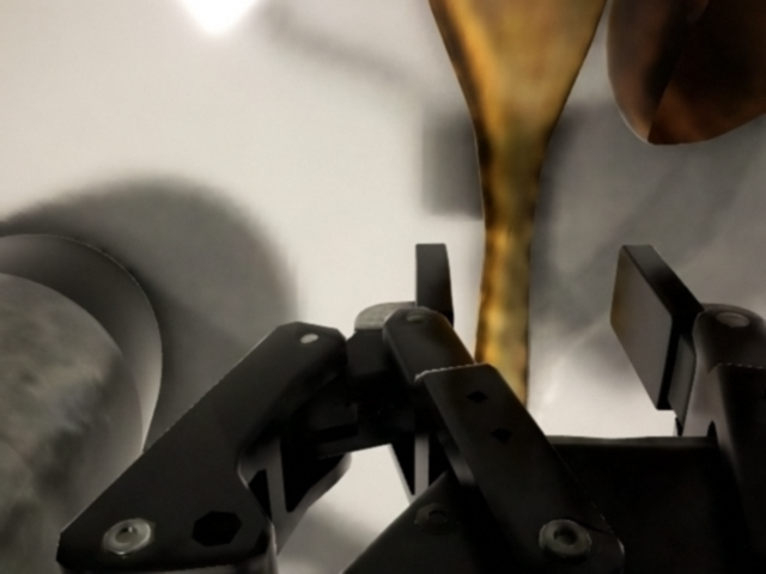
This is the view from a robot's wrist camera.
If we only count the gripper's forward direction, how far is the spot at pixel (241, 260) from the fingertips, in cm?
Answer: 5.8 cm
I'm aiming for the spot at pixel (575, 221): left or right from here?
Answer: Right
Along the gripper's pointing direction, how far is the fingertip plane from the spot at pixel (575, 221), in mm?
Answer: 58 mm
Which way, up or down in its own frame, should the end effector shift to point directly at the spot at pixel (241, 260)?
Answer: Down
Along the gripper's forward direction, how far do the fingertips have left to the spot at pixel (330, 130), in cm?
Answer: 5.7 cm
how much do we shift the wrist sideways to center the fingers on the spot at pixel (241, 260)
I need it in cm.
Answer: Left 8.4 cm
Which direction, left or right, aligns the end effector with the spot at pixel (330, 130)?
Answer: Left
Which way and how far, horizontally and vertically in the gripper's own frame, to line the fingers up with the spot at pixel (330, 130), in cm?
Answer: Left 5.2 cm; up 2.1 cm
